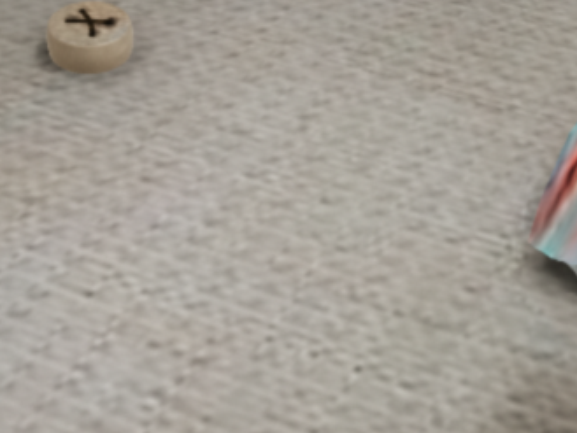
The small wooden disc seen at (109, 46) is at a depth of 47.6cm.
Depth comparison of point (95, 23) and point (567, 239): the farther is point (95, 23).
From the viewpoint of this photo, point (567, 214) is 41.7cm away.
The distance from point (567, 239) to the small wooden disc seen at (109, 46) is 14.6cm.
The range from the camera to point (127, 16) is 48.5cm.
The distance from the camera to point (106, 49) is 47.6cm.
